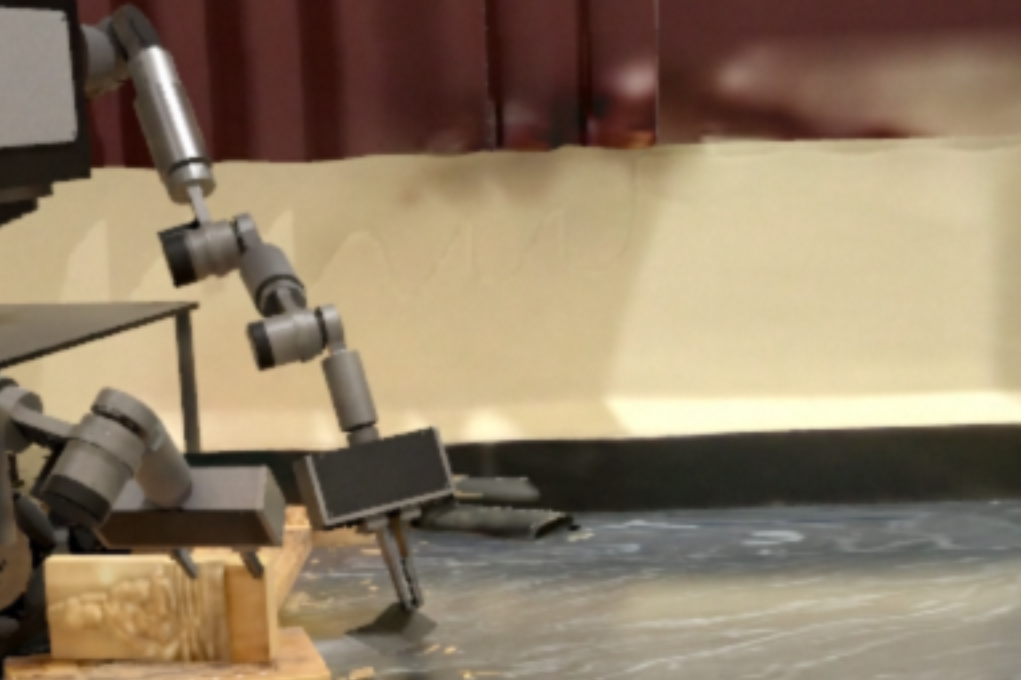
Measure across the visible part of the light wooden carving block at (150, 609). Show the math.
Actual size ~ 23.3 cm
Endpoints: (47, 609), (276, 609)
Size in pixels = 276 - 47 = 229 px
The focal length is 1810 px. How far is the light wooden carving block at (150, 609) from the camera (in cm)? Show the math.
Depth = focal length * actual size / size in pixels = 1810 * 23.3 / 229 = 184.2 cm
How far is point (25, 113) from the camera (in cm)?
193.7
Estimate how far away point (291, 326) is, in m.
1.944
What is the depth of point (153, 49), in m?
2.240
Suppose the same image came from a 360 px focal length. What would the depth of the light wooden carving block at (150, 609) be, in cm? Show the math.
Depth = focal length * actual size / size in pixels = 360 * 23.3 / 229 = 36.6 cm
